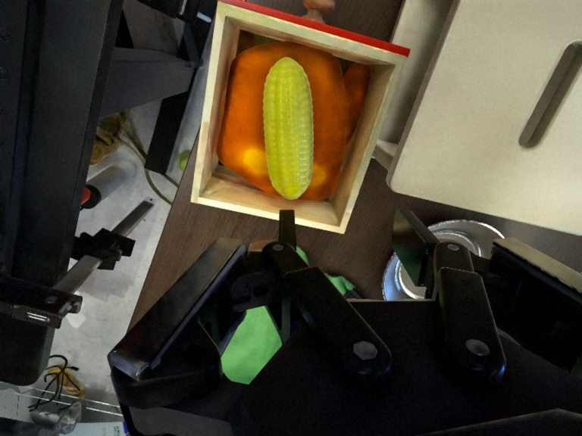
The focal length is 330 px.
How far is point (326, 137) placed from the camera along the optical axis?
0.243 meters

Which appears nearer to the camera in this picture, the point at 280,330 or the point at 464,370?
the point at 464,370

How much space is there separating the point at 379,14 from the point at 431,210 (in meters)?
0.188

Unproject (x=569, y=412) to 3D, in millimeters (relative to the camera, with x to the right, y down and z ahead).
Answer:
(37, 26, 44)

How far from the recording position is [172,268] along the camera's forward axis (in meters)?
0.360

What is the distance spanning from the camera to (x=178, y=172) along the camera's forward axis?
1034 mm

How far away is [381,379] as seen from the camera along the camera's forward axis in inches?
2.79

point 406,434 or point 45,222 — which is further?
point 45,222

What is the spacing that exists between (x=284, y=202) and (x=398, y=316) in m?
0.178

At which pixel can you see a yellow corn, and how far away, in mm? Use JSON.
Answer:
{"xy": [289, 146], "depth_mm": 215}

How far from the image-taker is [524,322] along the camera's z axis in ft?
0.396

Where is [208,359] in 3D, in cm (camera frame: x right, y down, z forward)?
(-1.9, 3.2, 7.6)

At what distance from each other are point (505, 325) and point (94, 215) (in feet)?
3.949

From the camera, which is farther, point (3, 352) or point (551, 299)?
point (3, 352)

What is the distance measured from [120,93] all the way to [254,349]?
40.8 cm

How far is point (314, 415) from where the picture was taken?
0.066 metres

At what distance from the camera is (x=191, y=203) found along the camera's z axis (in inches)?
12.97

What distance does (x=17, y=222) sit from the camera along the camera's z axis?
0.285 meters
